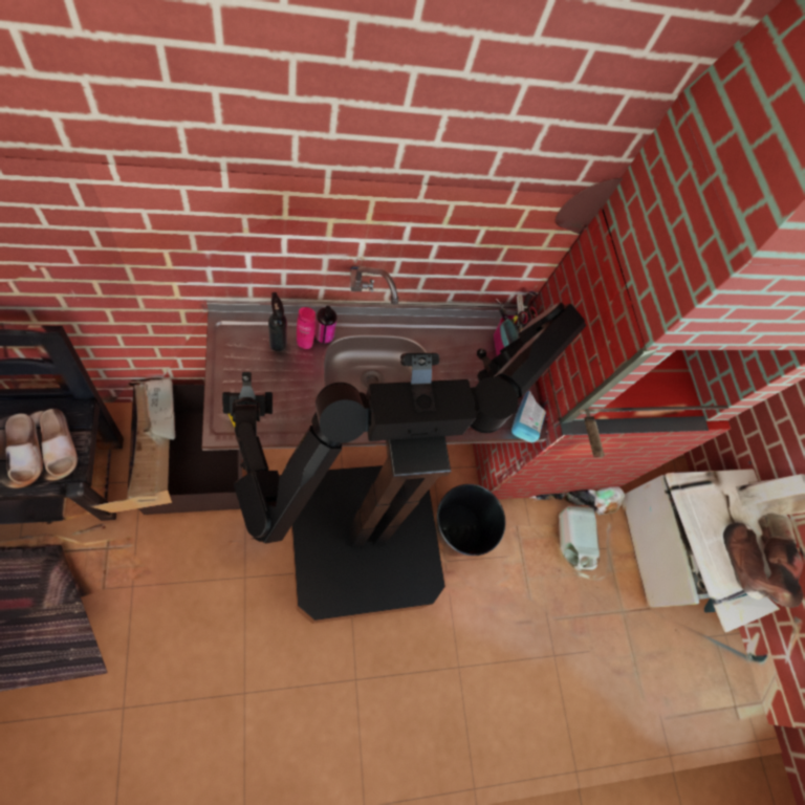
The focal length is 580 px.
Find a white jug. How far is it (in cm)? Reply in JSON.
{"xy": [575, 543], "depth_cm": 272.2}
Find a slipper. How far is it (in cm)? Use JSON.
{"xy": [58, 438], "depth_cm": 209.2}
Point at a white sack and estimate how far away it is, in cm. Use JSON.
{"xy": [166, 420], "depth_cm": 241.2}
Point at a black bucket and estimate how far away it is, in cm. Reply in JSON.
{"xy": [458, 521], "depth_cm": 278.6}
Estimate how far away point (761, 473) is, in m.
2.683
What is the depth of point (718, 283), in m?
1.325
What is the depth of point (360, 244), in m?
1.838
